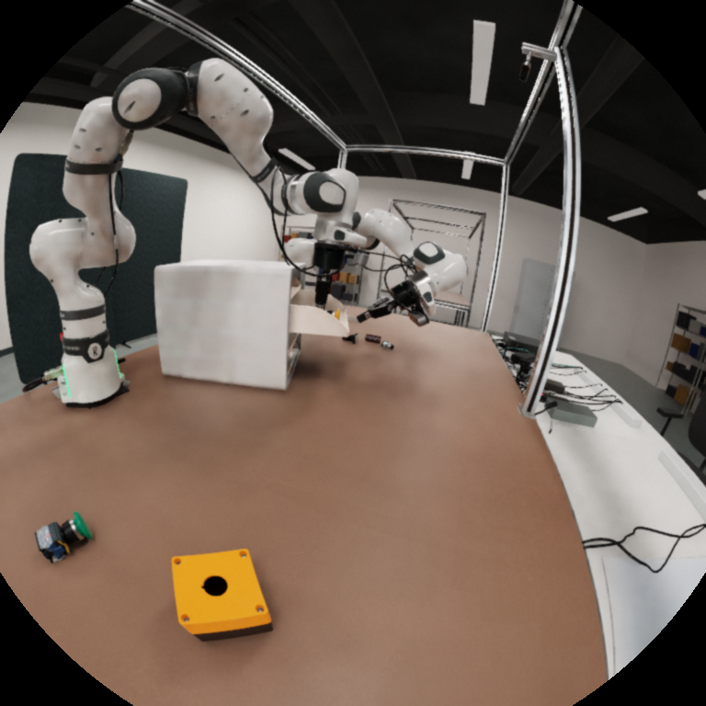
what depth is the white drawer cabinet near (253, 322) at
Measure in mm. around 604 mm
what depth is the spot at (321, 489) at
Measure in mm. around 393 mm
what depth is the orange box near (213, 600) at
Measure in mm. around 154 mm
